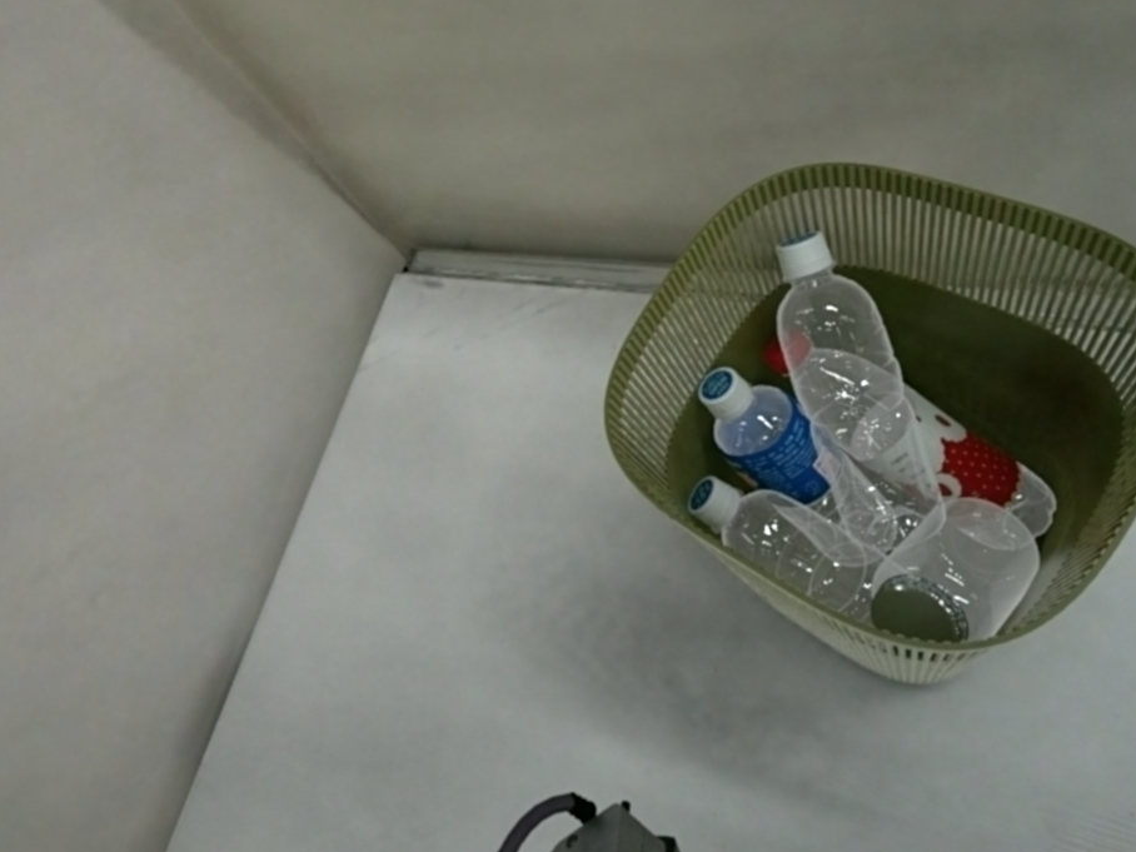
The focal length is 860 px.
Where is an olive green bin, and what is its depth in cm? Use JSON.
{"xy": [1047, 409], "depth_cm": 57.6}
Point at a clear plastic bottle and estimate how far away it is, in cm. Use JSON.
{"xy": [838, 319], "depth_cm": 52.6}
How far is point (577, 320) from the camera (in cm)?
88.9
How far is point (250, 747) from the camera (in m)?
0.818
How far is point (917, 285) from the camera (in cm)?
56.5
